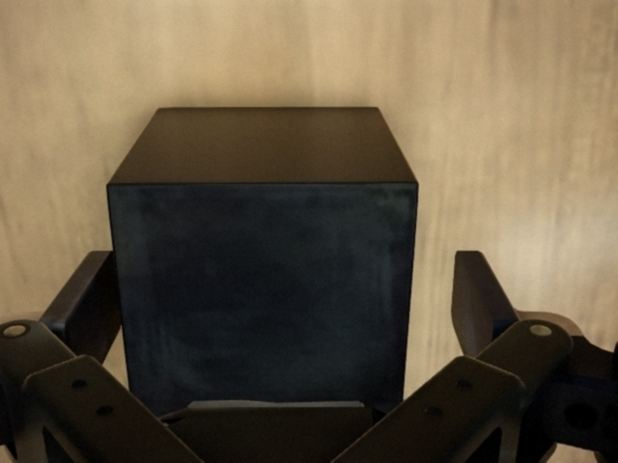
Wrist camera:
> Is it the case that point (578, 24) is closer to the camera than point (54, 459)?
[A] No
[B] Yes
[A]
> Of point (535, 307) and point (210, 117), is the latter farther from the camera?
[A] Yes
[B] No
[B]
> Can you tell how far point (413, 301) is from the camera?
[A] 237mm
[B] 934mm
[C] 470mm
[A]
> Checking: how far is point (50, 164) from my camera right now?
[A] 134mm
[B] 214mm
[B]
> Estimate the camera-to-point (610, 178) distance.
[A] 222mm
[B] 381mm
[A]
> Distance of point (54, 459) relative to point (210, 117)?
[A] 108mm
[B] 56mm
[A]
